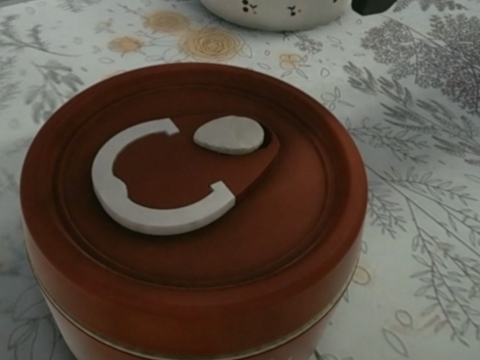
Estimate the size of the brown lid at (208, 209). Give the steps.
Real size ≈ 10.5 cm
Opposite edges: (20, 209), (367, 209)
Size in pixels = 367 − 20 = 347 px
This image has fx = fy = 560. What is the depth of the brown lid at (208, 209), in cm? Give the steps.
Depth = focal length × real size / size in pixels = 560 × 10.5 / 347 = 16.9 cm
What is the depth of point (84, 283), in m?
0.150
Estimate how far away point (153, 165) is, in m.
0.184
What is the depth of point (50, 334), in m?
0.205
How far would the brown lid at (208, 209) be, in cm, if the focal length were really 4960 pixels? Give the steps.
Depth = focal length × real size / size in pixels = 4960 × 10.5 / 347 = 150.1 cm
